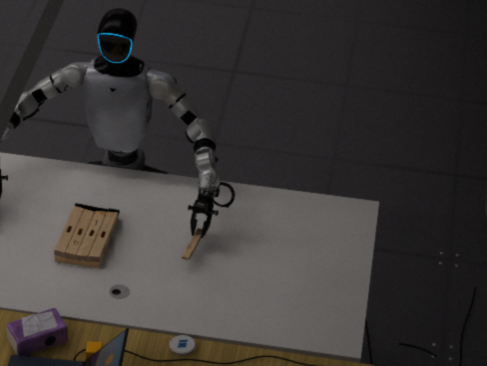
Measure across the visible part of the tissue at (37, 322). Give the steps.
Physical size ≈ 9.4 cm
Edge pixels: (23, 327), (54, 317)
Apparent size = √((54 − 23)² + (327 − 317)²) = 33 px
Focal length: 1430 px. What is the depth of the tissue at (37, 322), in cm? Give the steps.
Distance = focal length × physical size / apparent size = 1430 × 9.4 / 33 = 407.3 cm
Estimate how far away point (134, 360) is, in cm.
396.2
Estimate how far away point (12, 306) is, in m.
4.111
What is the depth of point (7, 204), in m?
4.461
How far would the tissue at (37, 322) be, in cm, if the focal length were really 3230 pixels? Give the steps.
Distance = focal length × physical size / apparent size = 3230 × 9.4 / 33 = 920.1 cm
